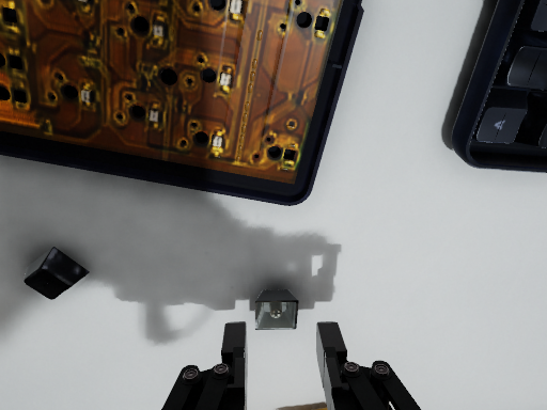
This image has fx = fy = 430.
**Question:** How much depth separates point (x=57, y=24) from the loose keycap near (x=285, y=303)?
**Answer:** 3.2 inches

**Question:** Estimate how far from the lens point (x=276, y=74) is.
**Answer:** 4.7 inches

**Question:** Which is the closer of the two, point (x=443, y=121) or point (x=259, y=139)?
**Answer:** Point (x=259, y=139)

